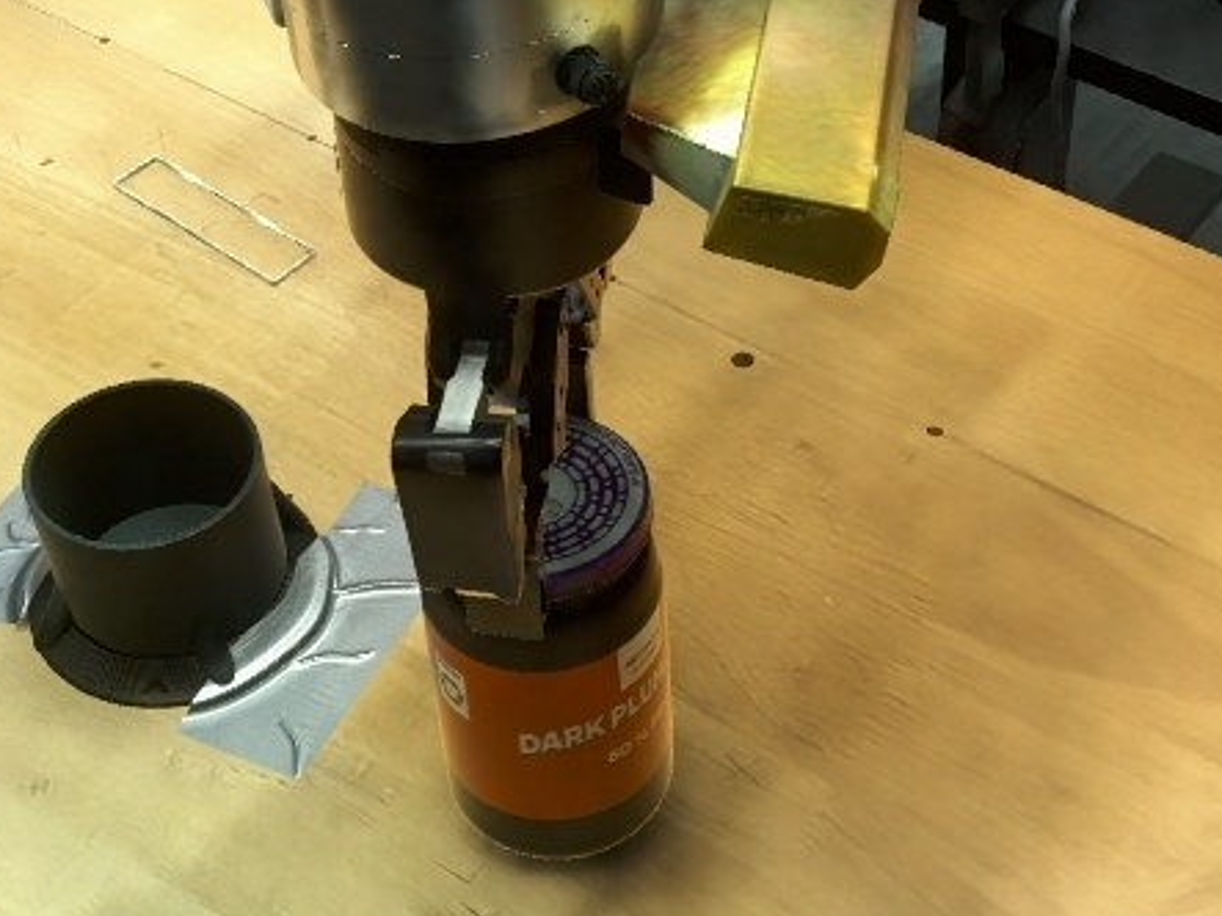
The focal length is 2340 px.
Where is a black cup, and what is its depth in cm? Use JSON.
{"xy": [117, 564], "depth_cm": 75.3}
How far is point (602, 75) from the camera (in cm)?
50.3
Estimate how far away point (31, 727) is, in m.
0.783
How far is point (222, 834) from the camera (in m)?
0.746
